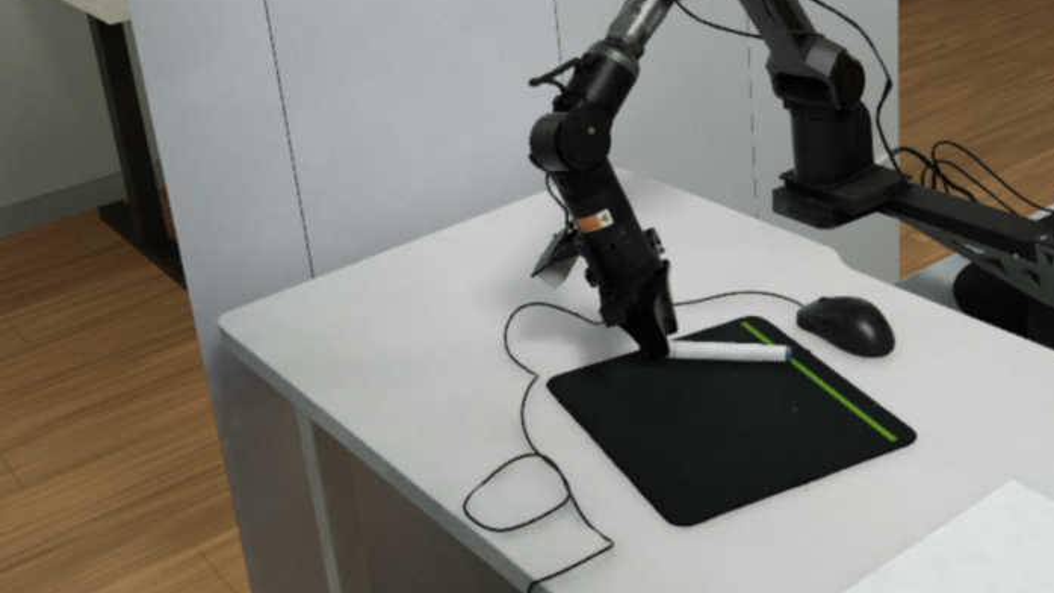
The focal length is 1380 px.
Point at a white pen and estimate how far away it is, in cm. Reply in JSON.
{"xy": [720, 354], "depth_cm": 136.3}
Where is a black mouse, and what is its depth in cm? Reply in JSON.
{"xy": [861, 319], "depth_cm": 135.8}
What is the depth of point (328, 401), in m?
1.370
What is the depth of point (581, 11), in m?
1.855
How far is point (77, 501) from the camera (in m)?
2.556
